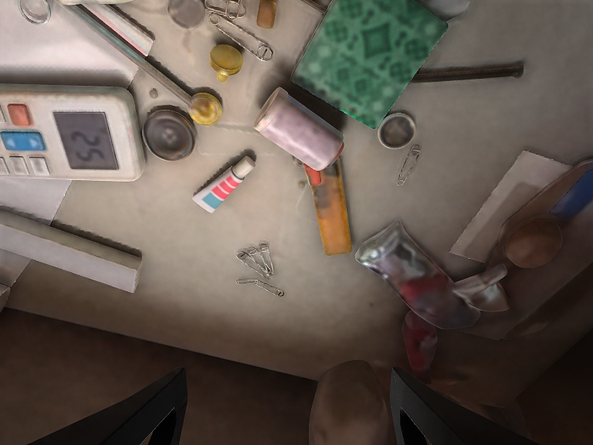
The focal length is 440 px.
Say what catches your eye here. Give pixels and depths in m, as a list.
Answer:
- orange bar (336, 241): 0.306 m
- green patterned pack (333, 63): 0.238 m
- long narrow white box (85, 263): 0.315 m
- lilac thread spool (296, 118): 0.239 m
- white remote control (76, 140): 0.255 m

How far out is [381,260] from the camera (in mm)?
314

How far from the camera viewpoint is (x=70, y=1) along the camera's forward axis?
0.714 feet

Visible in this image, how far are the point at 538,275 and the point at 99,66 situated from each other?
0.325 meters

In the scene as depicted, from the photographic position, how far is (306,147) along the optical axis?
246 mm

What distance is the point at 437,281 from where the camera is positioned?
325mm

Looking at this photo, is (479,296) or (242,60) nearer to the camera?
(242,60)

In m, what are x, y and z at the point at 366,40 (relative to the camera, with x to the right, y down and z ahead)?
(0.036, -0.095, 0.230)

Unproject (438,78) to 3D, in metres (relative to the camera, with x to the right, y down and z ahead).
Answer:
(0.078, -0.080, 0.244)

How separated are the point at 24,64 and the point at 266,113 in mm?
141

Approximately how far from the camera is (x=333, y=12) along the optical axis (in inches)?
8.83

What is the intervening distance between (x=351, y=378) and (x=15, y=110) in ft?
0.985

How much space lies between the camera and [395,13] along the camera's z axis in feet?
0.729

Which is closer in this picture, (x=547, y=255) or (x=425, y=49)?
(x=425, y=49)

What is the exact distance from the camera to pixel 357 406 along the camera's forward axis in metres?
0.326

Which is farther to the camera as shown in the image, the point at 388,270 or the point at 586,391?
the point at 586,391

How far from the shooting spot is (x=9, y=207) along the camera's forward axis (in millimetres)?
304
